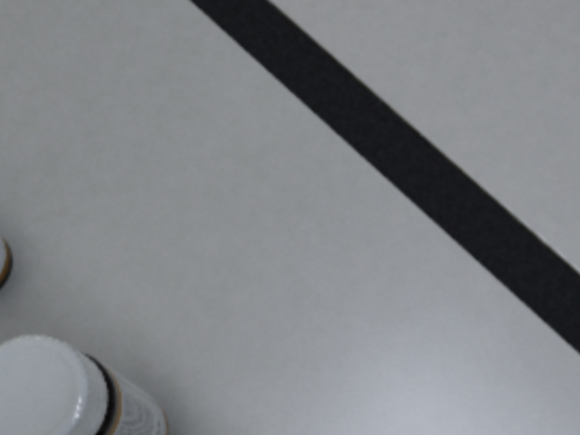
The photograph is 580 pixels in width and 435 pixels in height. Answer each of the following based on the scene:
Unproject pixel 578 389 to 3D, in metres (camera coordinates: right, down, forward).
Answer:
(0.084, 0.050, 0.216)

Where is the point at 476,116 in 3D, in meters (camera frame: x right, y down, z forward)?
(0.061, -0.032, 0.250)

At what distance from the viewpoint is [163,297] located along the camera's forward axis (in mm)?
231

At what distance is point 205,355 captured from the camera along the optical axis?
224 mm

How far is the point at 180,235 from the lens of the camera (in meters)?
0.238

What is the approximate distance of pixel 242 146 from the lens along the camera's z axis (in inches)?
9.79

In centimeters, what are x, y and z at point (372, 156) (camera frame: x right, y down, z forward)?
(2.7, -1.9, 24.7)

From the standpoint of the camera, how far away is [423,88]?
0.254 meters

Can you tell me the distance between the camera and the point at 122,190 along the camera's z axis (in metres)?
0.245

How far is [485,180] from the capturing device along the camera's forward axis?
0.792ft

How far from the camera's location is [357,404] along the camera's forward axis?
0.217 metres

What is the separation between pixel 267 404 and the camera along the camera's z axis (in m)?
0.218
